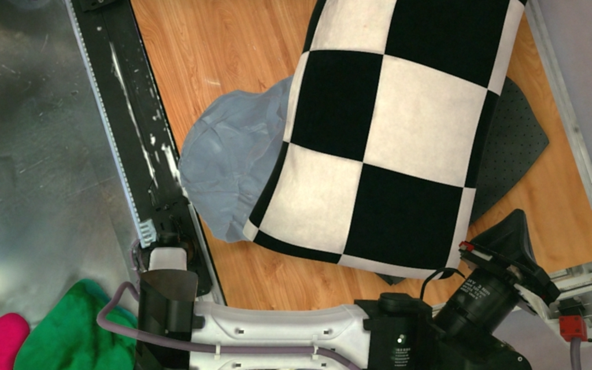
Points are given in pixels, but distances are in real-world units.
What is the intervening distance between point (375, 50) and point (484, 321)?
37.1 centimetres

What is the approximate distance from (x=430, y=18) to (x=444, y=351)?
42.6 cm

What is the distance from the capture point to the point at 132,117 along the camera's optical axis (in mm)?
859

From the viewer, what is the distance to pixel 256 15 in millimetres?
829

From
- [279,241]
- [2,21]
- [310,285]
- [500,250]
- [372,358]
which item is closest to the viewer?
[372,358]

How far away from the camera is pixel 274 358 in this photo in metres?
0.41

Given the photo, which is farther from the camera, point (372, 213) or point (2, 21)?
point (2, 21)

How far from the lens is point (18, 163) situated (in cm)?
89.5

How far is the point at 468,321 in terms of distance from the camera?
18.34 inches

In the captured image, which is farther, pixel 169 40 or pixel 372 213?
pixel 169 40

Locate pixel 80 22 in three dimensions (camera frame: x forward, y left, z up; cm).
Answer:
(86.9, 44.4, 33.4)

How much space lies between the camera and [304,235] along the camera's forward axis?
0.63 meters

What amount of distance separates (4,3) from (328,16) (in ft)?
2.34

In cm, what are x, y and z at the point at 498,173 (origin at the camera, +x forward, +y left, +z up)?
(76.8, -36.8, 2.2)

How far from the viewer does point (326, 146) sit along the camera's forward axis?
612 mm

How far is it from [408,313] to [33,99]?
861mm

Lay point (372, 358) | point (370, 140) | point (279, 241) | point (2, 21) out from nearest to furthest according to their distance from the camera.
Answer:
point (372, 358) → point (370, 140) → point (279, 241) → point (2, 21)

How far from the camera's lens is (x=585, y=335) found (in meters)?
0.37

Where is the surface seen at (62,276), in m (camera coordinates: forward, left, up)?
(0.888, 0.492, -0.193)

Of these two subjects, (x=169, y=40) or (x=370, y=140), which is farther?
(x=169, y=40)

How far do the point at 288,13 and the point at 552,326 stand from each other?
2.234 feet

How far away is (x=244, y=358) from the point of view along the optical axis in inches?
16.11

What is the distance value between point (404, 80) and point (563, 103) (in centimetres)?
40.6
